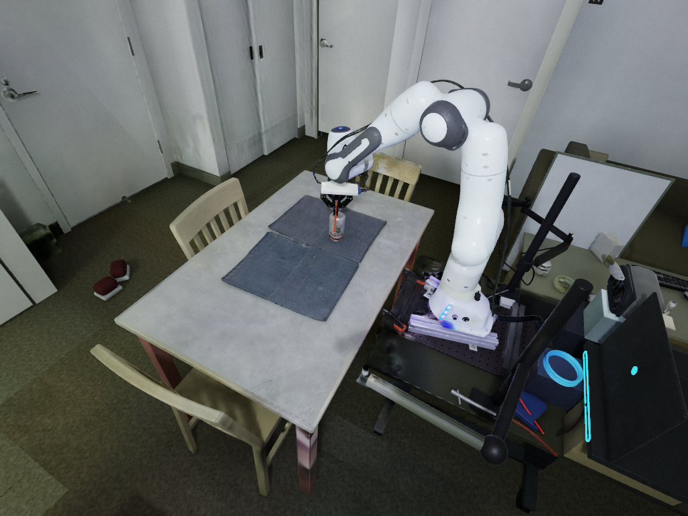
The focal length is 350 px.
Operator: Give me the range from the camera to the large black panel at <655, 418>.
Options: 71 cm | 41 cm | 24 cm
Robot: 71 cm
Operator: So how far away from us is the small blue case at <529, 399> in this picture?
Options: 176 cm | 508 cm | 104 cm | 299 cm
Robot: 104 cm
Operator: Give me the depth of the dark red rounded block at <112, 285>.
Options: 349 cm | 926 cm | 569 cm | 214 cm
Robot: 214 cm
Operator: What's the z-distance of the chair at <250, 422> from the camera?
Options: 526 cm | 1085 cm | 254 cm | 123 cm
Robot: 123 cm
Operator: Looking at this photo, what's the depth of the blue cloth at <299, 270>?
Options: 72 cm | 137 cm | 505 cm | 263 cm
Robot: 137 cm
